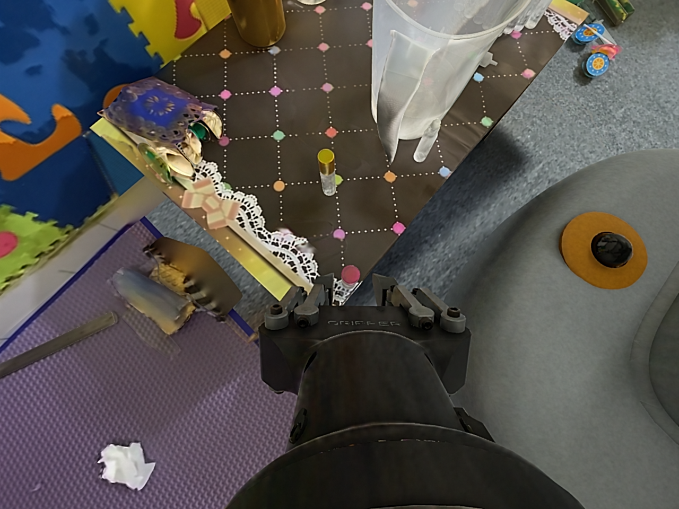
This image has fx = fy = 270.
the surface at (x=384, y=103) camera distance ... 24.3 centimeters.
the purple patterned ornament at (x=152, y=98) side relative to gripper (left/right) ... Left.
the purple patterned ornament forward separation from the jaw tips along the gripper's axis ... 14.8 centimeters.
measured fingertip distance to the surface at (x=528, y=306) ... 22.5 centimeters.
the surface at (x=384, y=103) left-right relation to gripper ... Right.
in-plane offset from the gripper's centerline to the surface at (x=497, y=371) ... 16.9 centimeters to the right; 12.9 centimeters down.
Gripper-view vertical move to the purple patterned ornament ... Up.
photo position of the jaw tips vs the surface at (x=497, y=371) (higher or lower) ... Higher.
